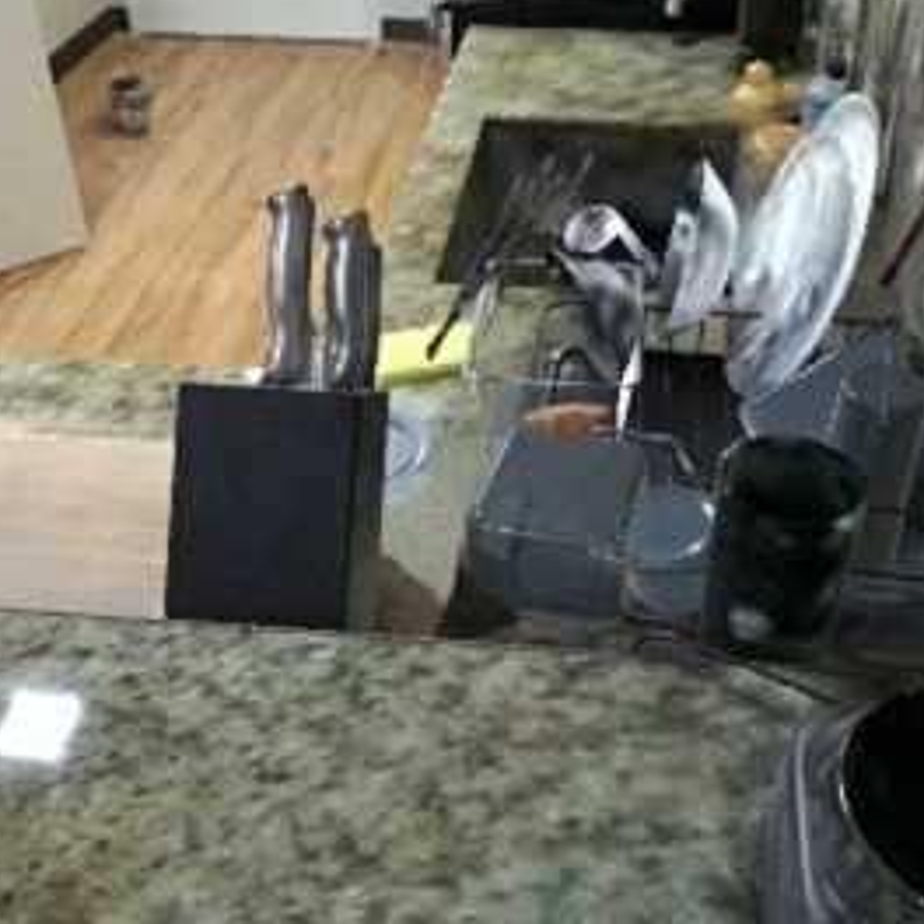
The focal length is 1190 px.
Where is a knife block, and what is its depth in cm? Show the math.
Position in the image: (250, 537)
Opposite edges: (179, 398), (388, 412)
Apparent span = √((388 - 179)² + (412 - 398)²) = 209 px
Actual span ≈ 15.0 cm
Distance from the camera = focal length × actual span / apparent span = 1190 × 15.0 / 209 = 85.4 cm
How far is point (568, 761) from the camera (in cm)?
68.3
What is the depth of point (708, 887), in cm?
61.8
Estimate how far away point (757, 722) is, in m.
0.707
